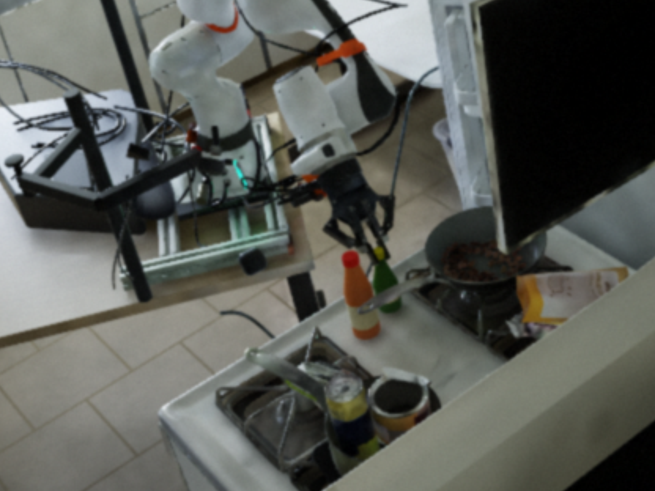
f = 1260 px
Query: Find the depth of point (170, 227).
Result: Approximately 9.0 ft.
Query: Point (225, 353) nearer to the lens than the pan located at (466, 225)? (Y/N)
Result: N.
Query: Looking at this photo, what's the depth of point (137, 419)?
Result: Approximately 11.2 ft.
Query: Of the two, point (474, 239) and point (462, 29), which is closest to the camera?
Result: Point (474, 239).
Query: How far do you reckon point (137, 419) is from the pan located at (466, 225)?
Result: Approximately 4.9 ft.
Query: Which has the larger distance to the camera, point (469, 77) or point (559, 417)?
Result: Point (469, 77).
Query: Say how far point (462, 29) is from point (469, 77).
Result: Approximately 0.4 ft.
